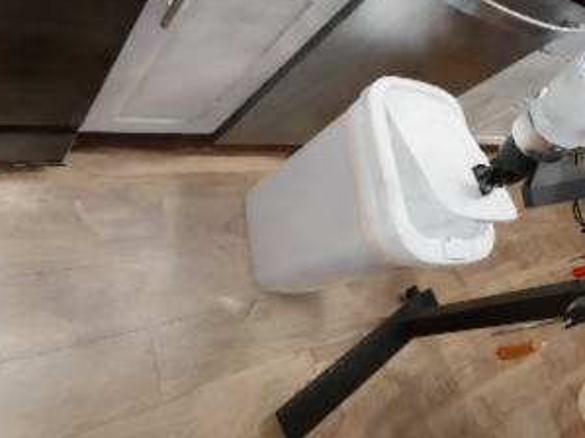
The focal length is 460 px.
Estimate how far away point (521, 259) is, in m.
2.079
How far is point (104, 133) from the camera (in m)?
1.102
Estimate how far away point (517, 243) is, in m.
2.105
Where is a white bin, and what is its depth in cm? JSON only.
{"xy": [411, 216], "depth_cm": 113.5}
